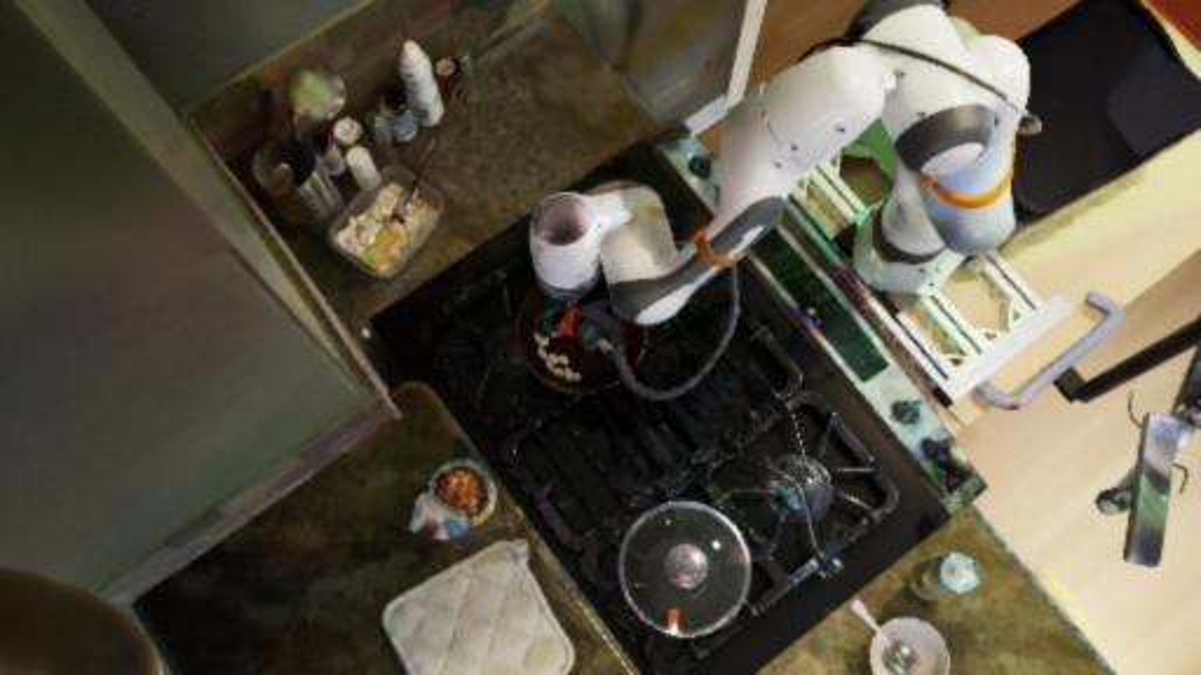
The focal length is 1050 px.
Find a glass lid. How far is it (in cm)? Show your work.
Position in the image: (707, 554)
Endpoints: (684, 501), (684, 636)
Apparent size = 636 - 501 = 135 px
True size ≈ 19.1 cm
Depth = focal length · true size / apparent size = 1050 · 19.1 / 135 = 148.6 cm
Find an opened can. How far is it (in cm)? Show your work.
Position in the image: (449, 519)
Endpoints: (443, 538), (469, 459)
Apparent size = √((469 - 443)² + (538 - 459)²) = 83 px
True size ≈ 10.9 cm
Depth = focal length · true size / apparent size = 1050 · 10.9 / 83 = 137.9 cm
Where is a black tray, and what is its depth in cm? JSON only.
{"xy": [1157, 87], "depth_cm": 168.8}
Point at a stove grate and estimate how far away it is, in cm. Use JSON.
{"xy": [777, 352], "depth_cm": 165.9}
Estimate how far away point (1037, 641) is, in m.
1.558
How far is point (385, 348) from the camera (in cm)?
169.4
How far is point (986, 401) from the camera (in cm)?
176.7
